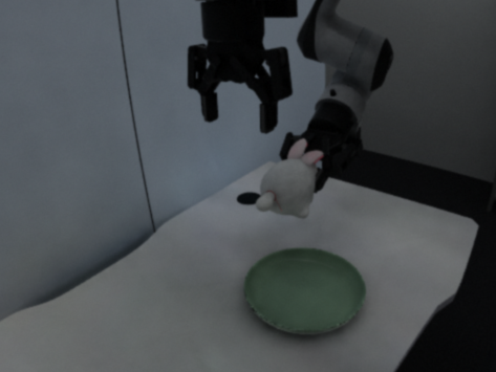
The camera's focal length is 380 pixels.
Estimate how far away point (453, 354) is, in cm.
122.8
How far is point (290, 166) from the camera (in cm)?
57.6
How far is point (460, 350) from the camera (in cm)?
123.7
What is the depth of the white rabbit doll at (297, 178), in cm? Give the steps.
True span ≈ 7.8 cm
Edge pixels: (267, 171), (314, 183)
Span in the image = √((314 - 267)² + (183 - 171)²) = 49 px
Distance from the camera = focal length · true span / span in the image = 380 · 7.8 / 49 = 60.5 cm
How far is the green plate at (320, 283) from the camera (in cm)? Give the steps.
True span ≈ 19.9 cm
Edge pixels: (244, 290), (365, 290)
Span in the image = 365 - 244 = 121 px
Distance from the camera = focal length · true span / span in the image = 380 · 19.9 / 121 = 62.5 cm
